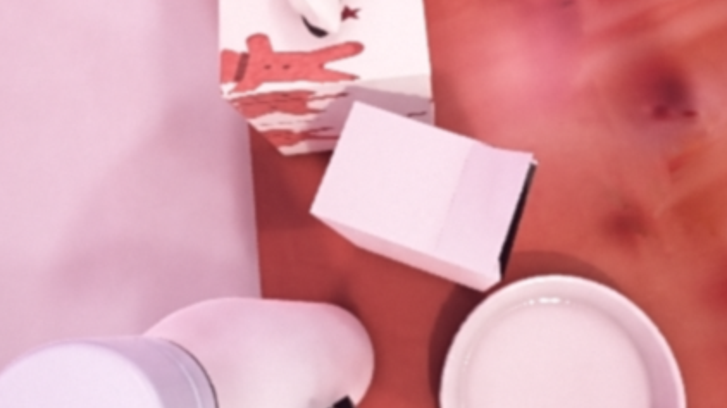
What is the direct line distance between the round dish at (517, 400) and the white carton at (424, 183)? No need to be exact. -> 18 cm
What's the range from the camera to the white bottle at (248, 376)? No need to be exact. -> 20 cm
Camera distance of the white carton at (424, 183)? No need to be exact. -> 27 cm
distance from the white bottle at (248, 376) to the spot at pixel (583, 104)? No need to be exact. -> 31 cm
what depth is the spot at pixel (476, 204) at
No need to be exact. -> 26 cm
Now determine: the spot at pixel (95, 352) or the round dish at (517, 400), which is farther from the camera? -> the round dish at (517, 400)
